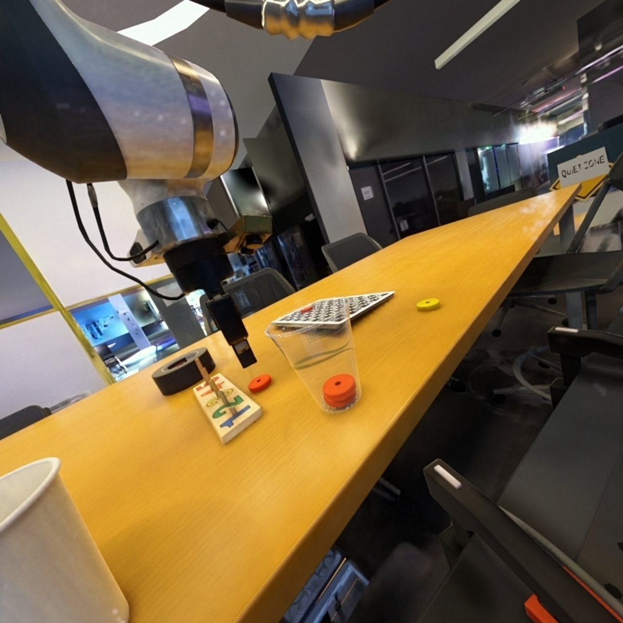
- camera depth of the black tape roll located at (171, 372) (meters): 0.46
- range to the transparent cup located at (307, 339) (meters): 0.20
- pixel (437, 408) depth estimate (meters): 1.42
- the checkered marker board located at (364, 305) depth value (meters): 0.51
